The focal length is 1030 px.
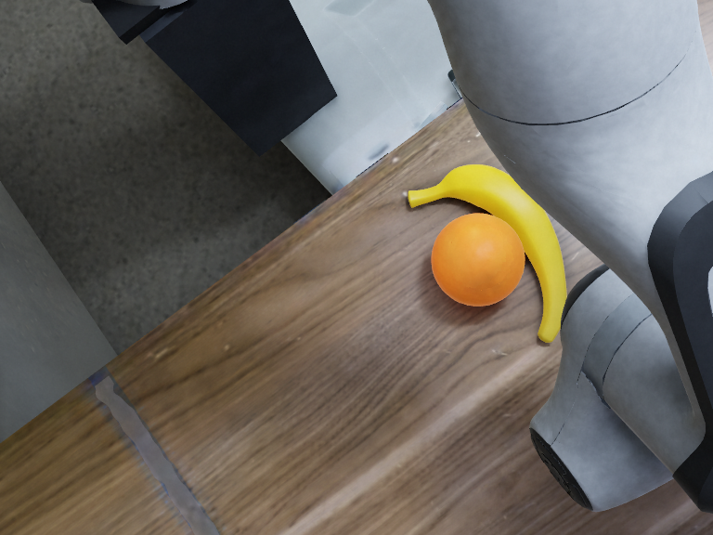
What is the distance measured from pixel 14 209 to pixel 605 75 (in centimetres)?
159.1

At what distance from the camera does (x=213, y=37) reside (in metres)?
1.040

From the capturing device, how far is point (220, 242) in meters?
1.809

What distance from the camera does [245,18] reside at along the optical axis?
1049 millimetres

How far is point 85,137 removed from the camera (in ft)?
6.104

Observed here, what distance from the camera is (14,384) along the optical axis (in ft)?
4.420

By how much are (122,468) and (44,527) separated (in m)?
0.088

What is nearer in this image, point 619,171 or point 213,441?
point 619,171

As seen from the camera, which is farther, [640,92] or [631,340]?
[631,340]

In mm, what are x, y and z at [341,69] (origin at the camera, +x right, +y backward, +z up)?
(-22, -1448, 280)

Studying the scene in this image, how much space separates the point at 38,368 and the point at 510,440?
822 millimetres

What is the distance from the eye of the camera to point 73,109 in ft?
6.132

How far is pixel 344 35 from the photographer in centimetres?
145.2

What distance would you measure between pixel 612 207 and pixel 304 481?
1.678 feet

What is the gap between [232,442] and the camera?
905 millimetres

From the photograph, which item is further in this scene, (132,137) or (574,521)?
(132,137)

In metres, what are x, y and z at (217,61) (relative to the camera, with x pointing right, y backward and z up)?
(-0.148, -1.094, 0.219)

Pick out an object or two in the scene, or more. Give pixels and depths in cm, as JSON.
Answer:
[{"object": "orange", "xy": [482, 259], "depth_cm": 82.3}]
